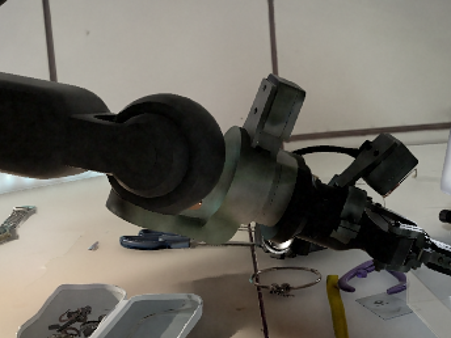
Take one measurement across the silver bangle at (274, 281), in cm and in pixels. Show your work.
Physical span: about 6.3 cm
Edges: (250, 281), (319, 281)
Span in pixels = 319 - 250 = 69 px
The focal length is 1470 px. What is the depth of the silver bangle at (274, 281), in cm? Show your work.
Distance = focal length * physical span / span in pixels = 1470 * 6.3 / 69 = 134.2 cm
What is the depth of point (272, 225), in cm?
117.9
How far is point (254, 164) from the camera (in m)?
1.143
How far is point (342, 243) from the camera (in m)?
1.184
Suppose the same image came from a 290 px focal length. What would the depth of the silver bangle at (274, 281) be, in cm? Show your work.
Distance = focal length * physical span / span in pixels = 290 * 6.3 / 69 = 26.5 cm
